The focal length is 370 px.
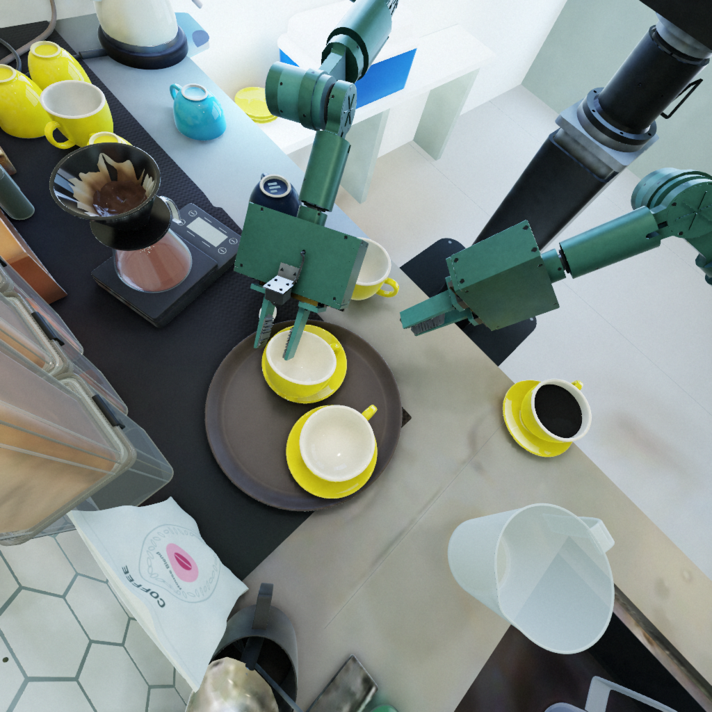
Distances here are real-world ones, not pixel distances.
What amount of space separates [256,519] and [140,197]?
1.397 feet

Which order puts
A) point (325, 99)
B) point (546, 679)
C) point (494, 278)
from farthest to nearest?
point (546, 679) > point (325, 99) > point (494, 278)

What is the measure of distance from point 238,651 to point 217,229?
23.17 inches

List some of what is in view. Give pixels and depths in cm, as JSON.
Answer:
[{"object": "black dripper", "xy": [121, 232], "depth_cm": 45.2}, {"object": "plastic measuring pitcher", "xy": [537, 565], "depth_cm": 46.5}, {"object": "white coffee bag", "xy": [135, 543], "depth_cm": 31.3}]

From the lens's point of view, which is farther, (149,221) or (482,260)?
(149,221)

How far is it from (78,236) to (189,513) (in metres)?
0.467

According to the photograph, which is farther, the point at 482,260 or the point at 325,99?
the point at 325,99

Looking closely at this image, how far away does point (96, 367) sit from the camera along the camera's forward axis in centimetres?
51.0

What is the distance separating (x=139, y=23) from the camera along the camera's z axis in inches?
27.58

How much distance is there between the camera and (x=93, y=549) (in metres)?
0.266

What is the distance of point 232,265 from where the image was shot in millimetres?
612

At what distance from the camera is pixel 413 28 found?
1226 millimetres

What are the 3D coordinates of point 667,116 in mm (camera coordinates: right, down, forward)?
(518, -398, 609)

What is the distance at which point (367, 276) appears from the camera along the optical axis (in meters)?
0.636

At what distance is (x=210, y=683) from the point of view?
324 mm

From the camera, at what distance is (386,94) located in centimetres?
133.3

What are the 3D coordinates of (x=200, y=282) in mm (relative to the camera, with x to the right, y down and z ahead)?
(-241, -114, 569)

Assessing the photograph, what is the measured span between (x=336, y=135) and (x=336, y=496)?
438mm
